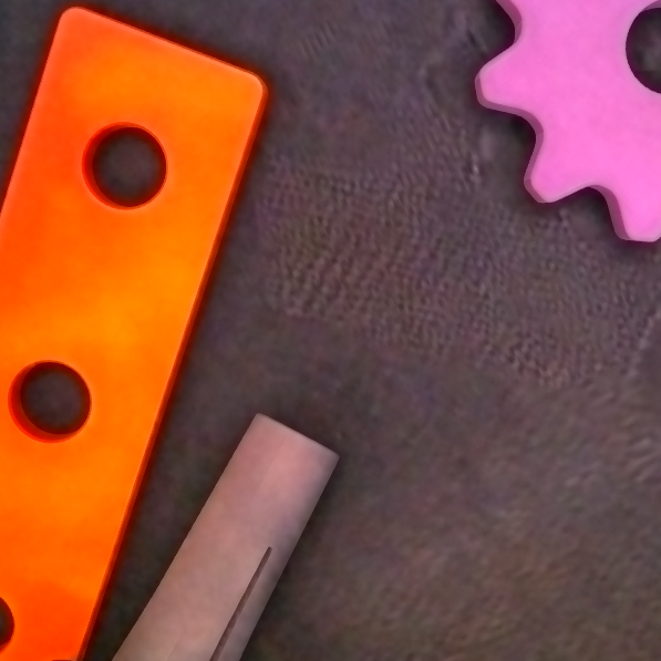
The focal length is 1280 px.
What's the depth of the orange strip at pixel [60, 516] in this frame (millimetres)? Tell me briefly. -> I'd estimate 190 mm.
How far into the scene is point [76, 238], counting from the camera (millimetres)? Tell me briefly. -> I'd say 186 mm.
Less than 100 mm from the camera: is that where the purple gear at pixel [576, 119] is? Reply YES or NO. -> NO
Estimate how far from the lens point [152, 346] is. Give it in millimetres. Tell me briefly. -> It's 187 mm away.
